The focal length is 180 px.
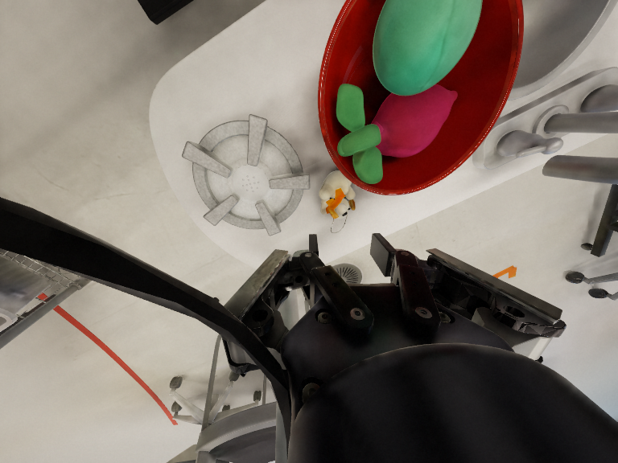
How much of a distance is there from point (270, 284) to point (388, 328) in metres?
0.06

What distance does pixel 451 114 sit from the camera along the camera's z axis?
0.596 feet

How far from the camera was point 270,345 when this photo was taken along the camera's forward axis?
70 millimetres

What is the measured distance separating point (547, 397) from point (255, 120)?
0.22 metres

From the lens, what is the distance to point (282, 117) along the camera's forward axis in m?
0.20

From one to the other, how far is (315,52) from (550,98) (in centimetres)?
27.7

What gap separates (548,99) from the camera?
213mm

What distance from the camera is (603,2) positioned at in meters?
0.19

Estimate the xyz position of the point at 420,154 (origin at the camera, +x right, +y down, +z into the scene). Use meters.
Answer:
(0.122, -0.084, 0.199)

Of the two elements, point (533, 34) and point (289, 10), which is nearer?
point (289, 10)

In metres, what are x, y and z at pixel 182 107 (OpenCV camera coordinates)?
(-0.132, -0.129, 0.190)

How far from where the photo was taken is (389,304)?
84 mm

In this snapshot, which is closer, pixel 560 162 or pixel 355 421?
pixel 355 421

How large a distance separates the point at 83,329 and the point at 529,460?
1.53 metres

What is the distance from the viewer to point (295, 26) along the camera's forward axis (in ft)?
0.56

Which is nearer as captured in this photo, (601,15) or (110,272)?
(110,272)

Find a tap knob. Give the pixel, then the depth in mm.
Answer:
[529, 144], 203 mm

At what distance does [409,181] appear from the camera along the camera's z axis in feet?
0.62
